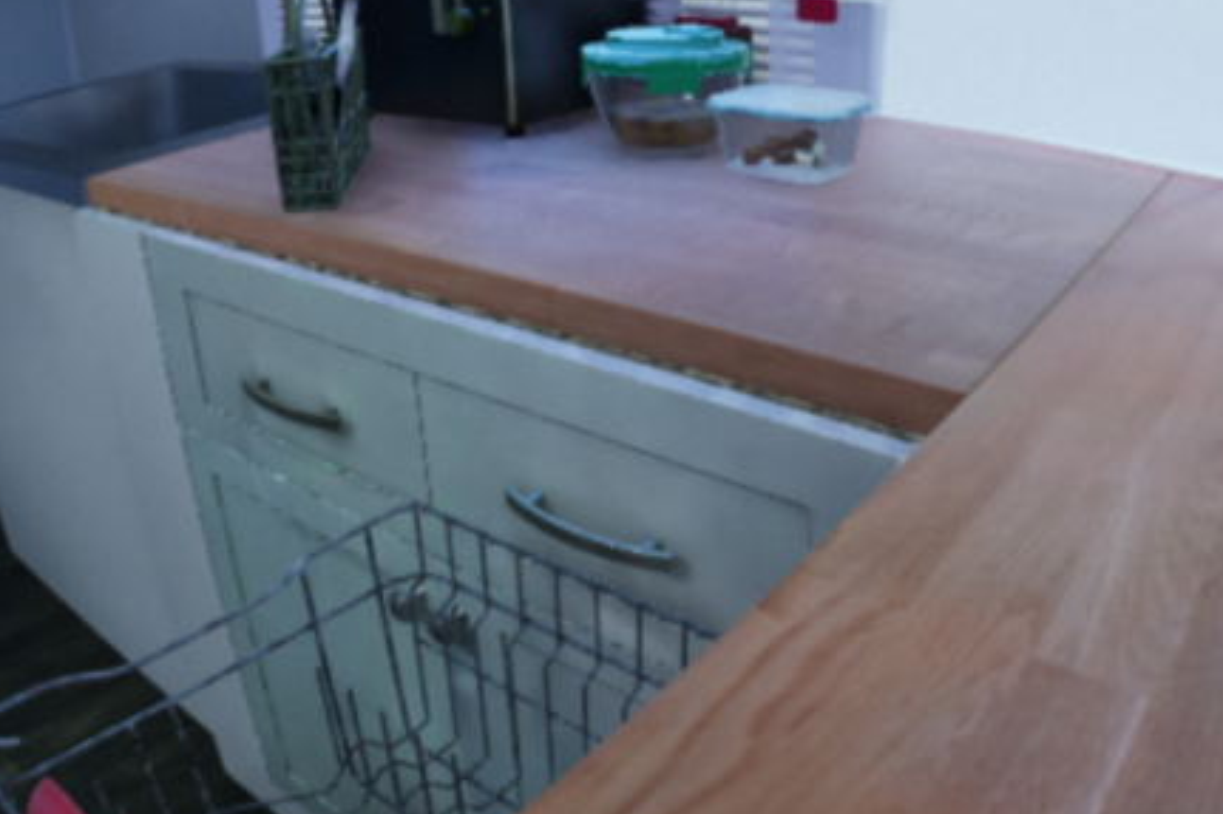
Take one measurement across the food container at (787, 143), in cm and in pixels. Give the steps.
Real size: about 12.6 cm
Opposite edges: (718, 125), (856, 141)
Size in the image = sqrt((856 - 718)^2 + (141 - 125)^2) = 139 px
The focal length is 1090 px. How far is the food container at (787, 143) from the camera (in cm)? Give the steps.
Depth = focal length * real size / size in the image = 1090 * 12.6 / 139 = 98.8 cm
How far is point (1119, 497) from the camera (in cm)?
44.0
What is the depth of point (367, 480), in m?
0.922
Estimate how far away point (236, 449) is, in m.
1.066
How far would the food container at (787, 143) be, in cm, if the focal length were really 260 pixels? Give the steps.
Depth = focal length * real size / size in the image = 260 * 12.6 / 139 = 23.6 cm
